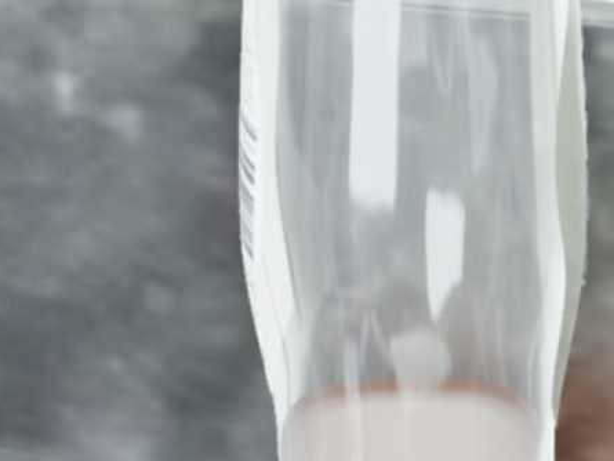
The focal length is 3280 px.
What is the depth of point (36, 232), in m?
0.651
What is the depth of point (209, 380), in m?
0.644
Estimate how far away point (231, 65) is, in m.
0.618
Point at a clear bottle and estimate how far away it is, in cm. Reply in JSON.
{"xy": [420, 318], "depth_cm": 50.9}
